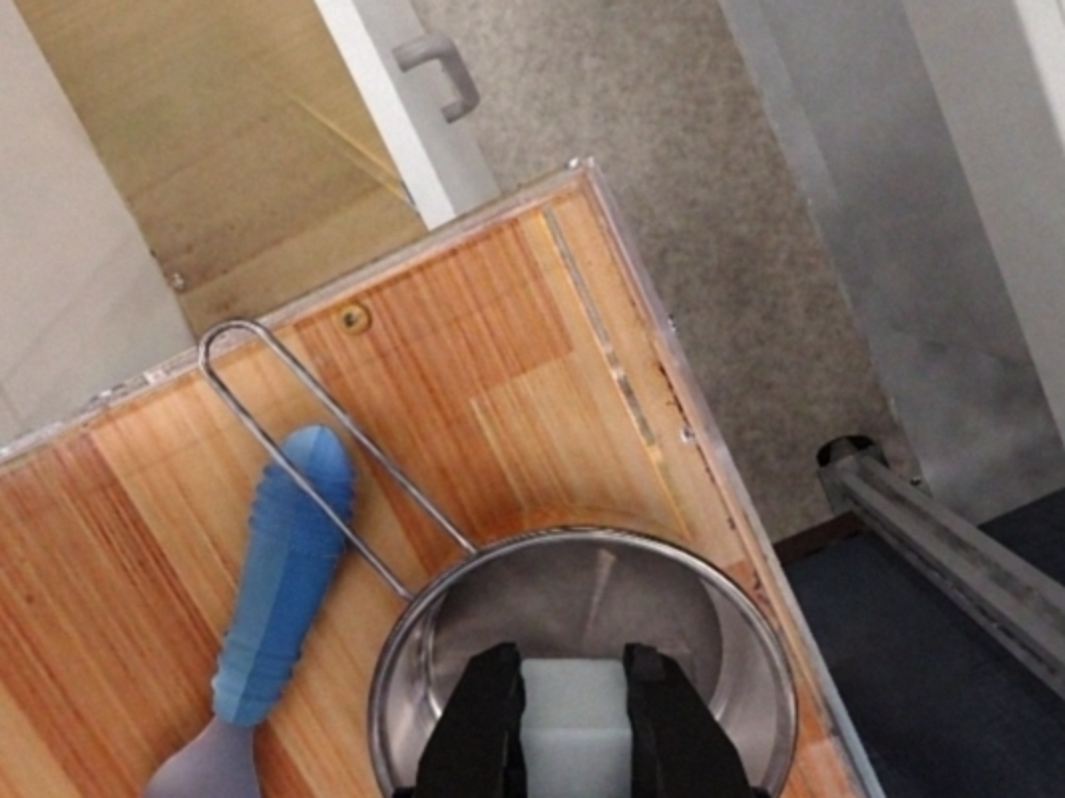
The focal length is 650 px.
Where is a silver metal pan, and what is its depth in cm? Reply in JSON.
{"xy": [675, 607], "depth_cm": 17.3}
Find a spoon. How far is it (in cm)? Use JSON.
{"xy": [267, 617], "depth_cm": 16.6}
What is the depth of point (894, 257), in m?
0.44
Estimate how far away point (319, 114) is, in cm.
22.8
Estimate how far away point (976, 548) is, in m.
0.45
